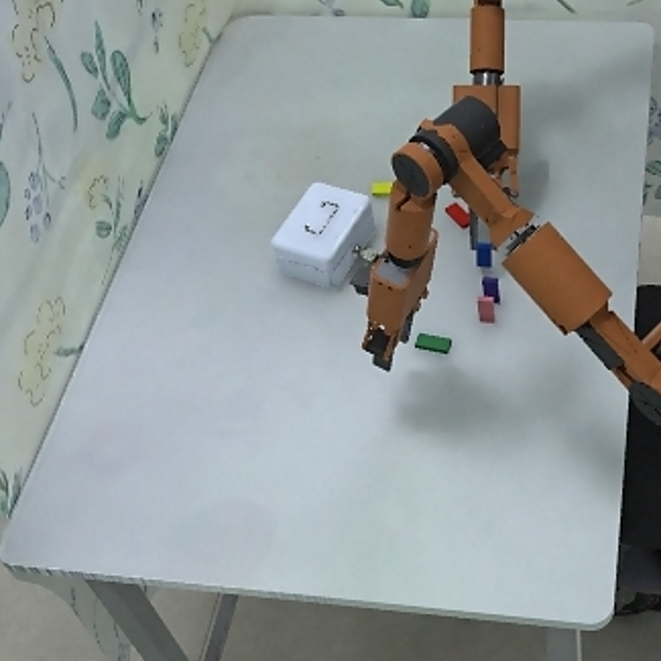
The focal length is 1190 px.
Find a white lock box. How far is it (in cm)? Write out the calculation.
Pixel: (334, 247)
Endpoints: (295, 276), (355, 193)
Apparent size = √((355 - 295)² + (276 - 193)²) = 102 px
Physical size ≈ 13.3 cm
Distance = focal length × physical size / apparent size = 1190 × 13.3 / 102 = 155.2 cm
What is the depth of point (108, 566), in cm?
130.8
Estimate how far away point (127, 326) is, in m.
1.52
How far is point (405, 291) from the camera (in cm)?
118.5
